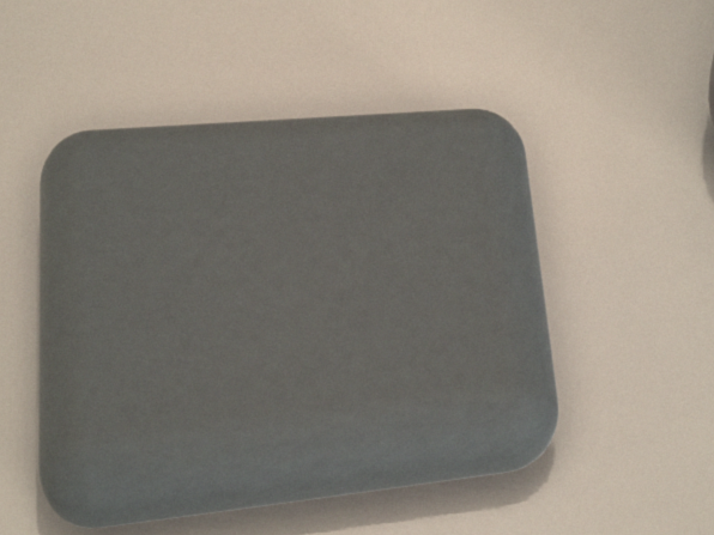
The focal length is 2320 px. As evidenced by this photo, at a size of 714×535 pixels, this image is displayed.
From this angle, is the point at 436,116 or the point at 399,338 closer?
the point at 399,338

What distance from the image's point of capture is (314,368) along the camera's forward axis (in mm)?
524

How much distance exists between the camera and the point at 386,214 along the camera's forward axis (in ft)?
1.80

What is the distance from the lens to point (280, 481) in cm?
51.8

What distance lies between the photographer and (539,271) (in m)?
0.55

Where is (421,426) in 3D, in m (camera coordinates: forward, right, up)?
(0.518, 0.014, -0.036)

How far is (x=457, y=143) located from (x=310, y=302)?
0.191ft

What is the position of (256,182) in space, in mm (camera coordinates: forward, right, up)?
(555, -24, 20)

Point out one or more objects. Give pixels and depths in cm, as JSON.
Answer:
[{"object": "flat grey-green case", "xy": [247, 286], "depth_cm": 53.7}]

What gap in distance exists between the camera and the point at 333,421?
51.7cm

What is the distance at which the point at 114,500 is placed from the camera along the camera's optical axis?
51.4cm

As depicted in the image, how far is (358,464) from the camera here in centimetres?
51.8

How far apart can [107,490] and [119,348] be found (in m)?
0.03

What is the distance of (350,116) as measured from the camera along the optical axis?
1.870 feet

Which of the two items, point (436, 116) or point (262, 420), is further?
point (436, 116)

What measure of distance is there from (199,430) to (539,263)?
0.310ft

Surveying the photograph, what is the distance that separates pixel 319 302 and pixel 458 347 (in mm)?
34
